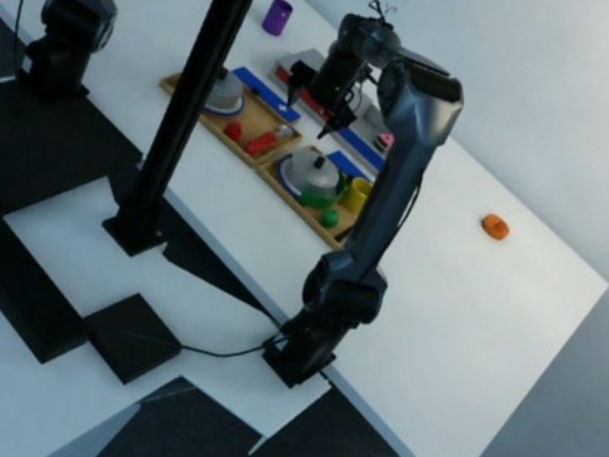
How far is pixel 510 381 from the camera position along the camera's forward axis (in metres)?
1.243

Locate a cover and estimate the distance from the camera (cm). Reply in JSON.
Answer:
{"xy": [323, 173], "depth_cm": 130.6}

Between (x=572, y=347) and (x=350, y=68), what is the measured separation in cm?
94.8

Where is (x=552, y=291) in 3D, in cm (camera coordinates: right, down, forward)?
(50.5, 12.8, 149.2)

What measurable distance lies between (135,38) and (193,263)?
0.861 metres

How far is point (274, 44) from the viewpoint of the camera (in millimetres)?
1644

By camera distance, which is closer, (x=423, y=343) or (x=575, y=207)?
(x=423, y=343)

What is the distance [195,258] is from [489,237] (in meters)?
0.949

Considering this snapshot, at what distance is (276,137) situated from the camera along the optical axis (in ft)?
4.519

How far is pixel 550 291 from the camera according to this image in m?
1.490

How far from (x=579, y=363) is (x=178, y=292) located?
1087mm

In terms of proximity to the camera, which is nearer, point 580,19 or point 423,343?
point 423,343

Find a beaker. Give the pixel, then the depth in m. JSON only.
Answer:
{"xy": [273, 18], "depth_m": 1.640}

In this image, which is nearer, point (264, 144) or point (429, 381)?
point (429, 381)

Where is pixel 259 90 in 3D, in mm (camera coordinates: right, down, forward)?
(-88, -267, 1424)

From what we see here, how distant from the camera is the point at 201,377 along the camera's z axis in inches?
38.45

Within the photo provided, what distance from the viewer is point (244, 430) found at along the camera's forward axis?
6.011ft

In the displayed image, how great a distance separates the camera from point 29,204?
1030 millimetres

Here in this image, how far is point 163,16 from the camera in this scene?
59.32 inches
